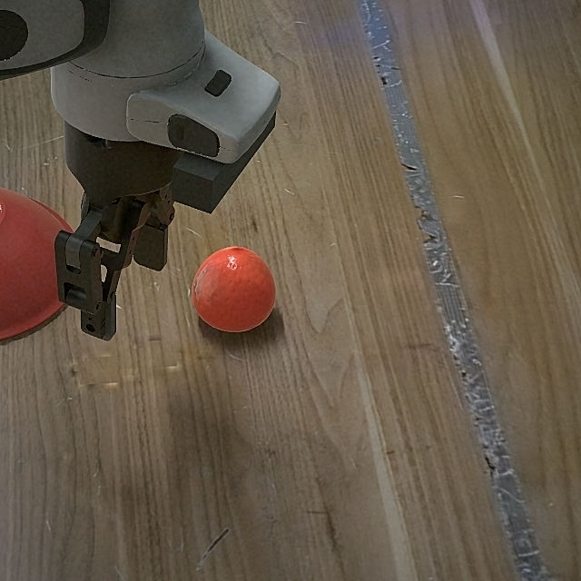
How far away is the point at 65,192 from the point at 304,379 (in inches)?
10.27

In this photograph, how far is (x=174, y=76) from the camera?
0.96m

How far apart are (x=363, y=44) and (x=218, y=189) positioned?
0.54 meters

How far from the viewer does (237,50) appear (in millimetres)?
1468

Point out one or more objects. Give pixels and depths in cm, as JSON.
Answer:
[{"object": "round fruit", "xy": [225, 280], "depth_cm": 119.3}]

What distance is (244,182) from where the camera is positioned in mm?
1346

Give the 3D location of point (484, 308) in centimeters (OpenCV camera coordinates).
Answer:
(14.3, 1.3, 126.3)

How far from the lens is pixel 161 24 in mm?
933

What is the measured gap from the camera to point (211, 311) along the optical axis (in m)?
1.20

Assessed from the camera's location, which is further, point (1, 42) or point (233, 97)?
point (233, 97)

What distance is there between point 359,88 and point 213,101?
49.0cm

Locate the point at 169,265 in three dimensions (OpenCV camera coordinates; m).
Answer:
(-0.090, -0.019, 1.274)

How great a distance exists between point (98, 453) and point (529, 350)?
32.1 centimetres

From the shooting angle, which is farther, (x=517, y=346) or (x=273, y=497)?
(x=517, y=346)

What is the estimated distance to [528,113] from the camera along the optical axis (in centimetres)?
143.2

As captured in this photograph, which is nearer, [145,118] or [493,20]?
[145,118]

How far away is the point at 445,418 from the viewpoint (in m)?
1.18

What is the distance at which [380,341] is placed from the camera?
1.23 meters
